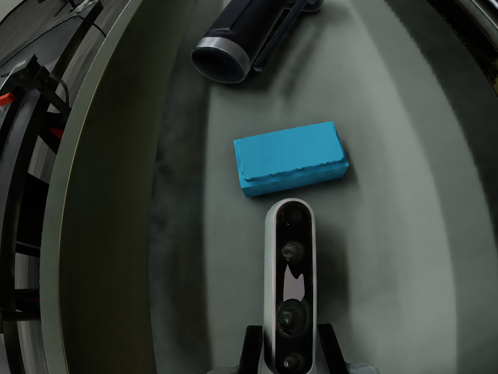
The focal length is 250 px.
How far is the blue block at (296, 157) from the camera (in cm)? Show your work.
True size ≈ 6.2 cm
Edge pixels: (237, 169), (343, 148)
Apparent size = √((343 − 237)² + (169 − 148)²) = 108 px
Distance from the camera = focal length × true size / apparent size = 250 × 6.2 / 108 = 14.4 cm
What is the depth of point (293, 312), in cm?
9.0
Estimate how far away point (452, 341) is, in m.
0.106
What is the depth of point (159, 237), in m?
0.146
